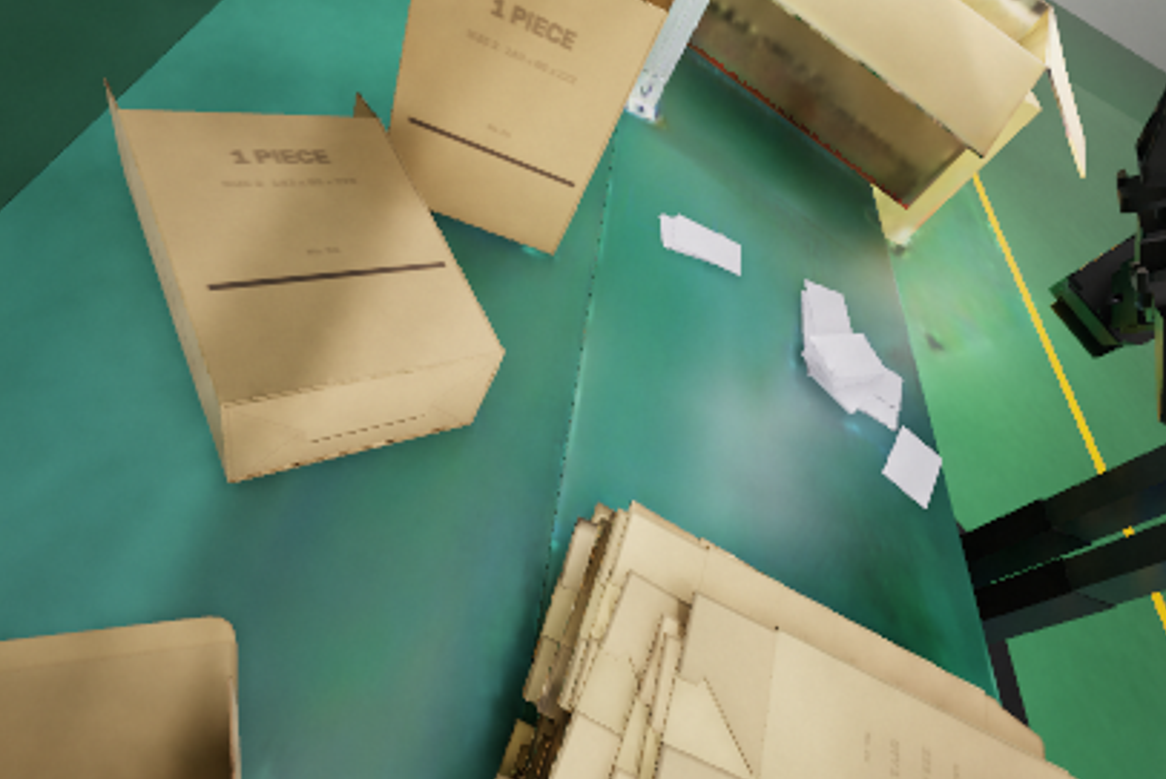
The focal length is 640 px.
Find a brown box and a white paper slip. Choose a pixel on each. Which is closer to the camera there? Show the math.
Brown box: pixel (268, 280), depth ≈ 36.9 cm
White paper slip: pixel (840, 357), depth ≈ 66.0 cm
Depths: 36.9 < 66.0
Closer: brown box
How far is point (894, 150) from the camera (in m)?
0.921
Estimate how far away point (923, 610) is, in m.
0.555
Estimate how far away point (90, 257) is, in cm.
43.3
